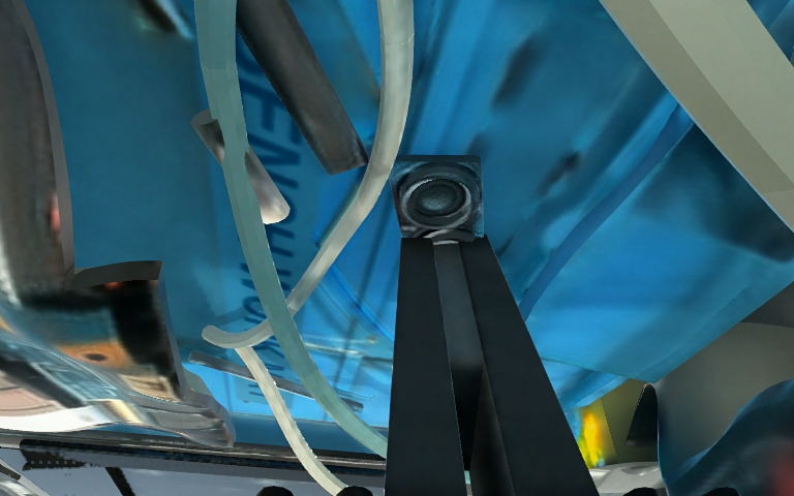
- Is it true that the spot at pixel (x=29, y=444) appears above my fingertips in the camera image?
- No.
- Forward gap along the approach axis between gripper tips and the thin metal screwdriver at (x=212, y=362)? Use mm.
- Around 19 millimeters forward.
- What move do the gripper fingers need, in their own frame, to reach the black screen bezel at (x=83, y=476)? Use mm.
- 135 millimeters to the left, 110 millimeters down and 27 millimeters forward to get there.
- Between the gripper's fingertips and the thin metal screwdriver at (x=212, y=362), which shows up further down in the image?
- In the image, the thin metal screwdriver at (x=212, y=362) appears further down.
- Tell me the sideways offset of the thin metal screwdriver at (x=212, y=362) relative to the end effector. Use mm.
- Roughly 67 millimeters to the left.
